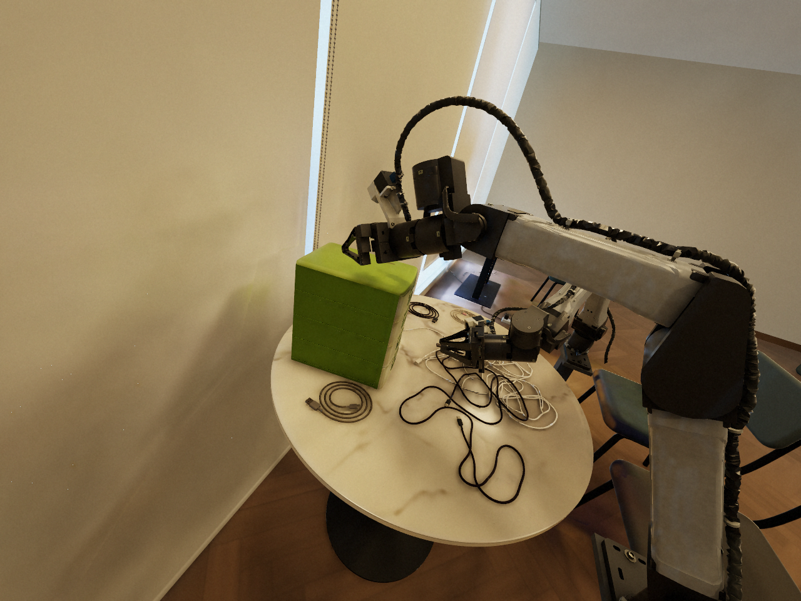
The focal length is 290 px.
Query: Would you mind estimating how wide the grey cable located at 316,405 is? No need to be exact.
Result: ~12cm
Query: Give me the range from the camera to the long black cable located at 520,485. No need to be exact.
Result: ~52cm
